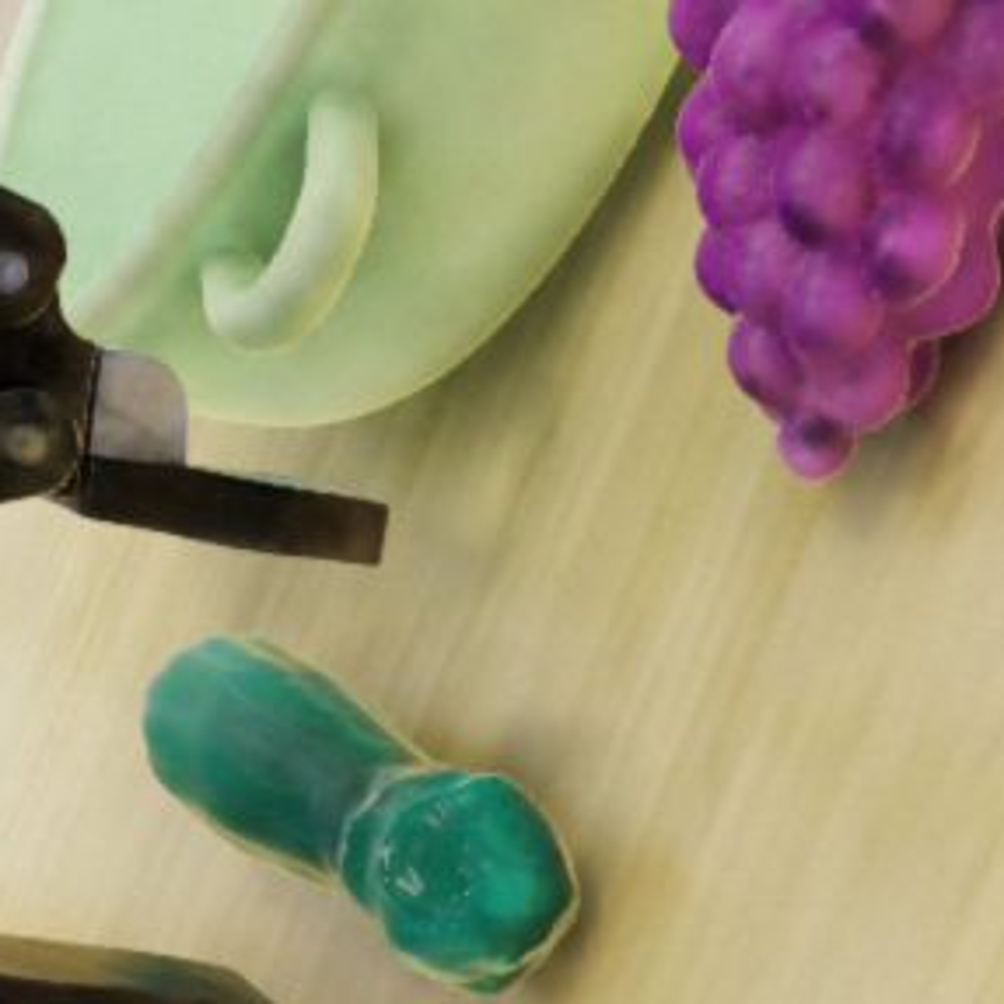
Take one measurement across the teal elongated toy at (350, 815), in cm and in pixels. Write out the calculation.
True size ≈ 2.2 cm
Edge pixels: (306, 880), (405, 737)
Size in the image = √((405 - 306)² + (880 - 737)²) = 174 px
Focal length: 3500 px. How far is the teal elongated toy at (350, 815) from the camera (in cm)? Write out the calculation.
Depth = focal length × true size / size in the image = 3500 × 2.2 / 174 = 44.3 cm
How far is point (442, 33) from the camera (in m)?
0.442
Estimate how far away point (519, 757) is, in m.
0.430
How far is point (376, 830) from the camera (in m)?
0.405
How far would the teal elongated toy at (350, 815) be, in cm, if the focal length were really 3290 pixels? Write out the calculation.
Depth = focal length × true size / size in the image = 3290 × 2.2 / 174 = 41.6 cm
